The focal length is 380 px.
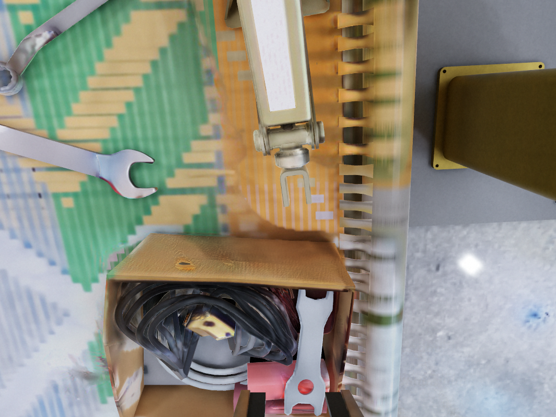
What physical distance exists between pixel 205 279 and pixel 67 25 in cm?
22.2

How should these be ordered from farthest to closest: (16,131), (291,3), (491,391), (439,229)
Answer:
(491,391) > (439,229) > (16,131) > (291,3)

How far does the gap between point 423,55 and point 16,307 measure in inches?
29.07

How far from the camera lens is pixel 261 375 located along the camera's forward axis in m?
0.308

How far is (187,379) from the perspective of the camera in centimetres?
33.5

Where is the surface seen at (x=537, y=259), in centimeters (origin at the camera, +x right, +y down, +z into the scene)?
(59.1, 11.6, 86.3)

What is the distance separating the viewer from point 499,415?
99.5cm

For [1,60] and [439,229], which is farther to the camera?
[439,229]

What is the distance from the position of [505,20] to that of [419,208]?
1.243 feet

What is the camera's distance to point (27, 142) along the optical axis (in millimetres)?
321

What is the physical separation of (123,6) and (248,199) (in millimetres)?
189

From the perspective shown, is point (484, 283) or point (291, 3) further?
point (484, 283)

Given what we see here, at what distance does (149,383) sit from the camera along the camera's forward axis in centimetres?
35.5

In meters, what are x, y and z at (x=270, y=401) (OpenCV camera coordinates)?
(-0.006, 0.166, 0.324)

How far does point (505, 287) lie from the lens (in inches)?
34.75

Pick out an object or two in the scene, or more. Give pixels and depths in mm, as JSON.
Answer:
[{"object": "silver ring spanner", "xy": [55, 25], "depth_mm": 283}, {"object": "black coiled cable", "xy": [280, 340], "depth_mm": 292}, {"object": "flat silver wrench", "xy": [318, 309], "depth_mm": 299}, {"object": "yellow plug block", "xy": [198, 319], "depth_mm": 284}]

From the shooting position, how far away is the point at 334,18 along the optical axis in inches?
12.07

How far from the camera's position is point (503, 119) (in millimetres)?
548
